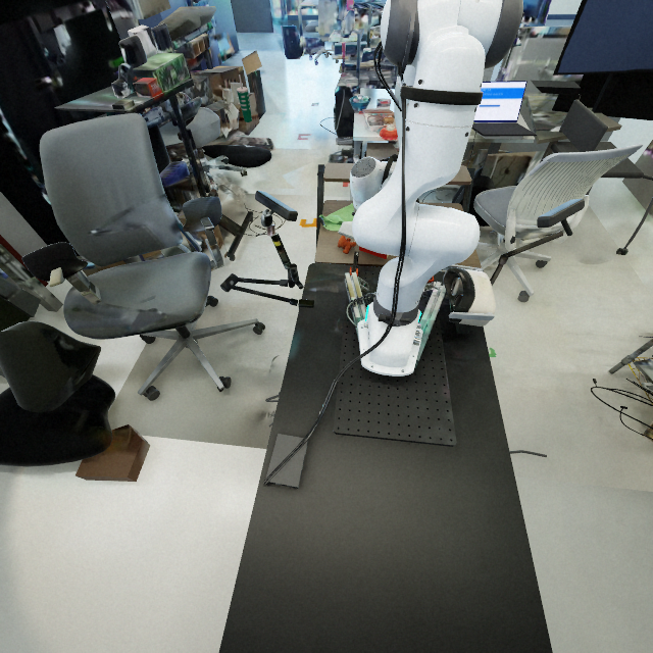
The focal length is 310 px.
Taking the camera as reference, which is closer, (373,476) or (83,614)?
(373,476)

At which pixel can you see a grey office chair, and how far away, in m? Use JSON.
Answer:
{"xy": [134, 215], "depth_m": 1.405}

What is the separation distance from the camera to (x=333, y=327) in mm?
1000

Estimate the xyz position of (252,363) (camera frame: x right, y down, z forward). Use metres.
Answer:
(-0.418, 0.210, 1.772)

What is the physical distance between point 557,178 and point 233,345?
1.866m

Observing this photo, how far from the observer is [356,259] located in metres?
1.135

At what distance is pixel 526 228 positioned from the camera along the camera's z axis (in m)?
1.658

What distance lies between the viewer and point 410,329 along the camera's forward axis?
0.800m

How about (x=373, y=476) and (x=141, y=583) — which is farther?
(x=141, y=583)

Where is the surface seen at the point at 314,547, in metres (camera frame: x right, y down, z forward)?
(-0.024, 0.455, 0.646)

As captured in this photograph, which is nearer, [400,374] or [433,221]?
[433,221]

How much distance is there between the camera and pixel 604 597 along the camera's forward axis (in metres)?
1.141

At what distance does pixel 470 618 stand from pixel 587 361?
1.677 m

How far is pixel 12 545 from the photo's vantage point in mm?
1282

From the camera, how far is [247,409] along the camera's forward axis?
1.608m

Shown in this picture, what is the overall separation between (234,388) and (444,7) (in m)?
1.606

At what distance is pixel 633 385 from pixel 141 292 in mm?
2467

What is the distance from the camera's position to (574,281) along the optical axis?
2096mm
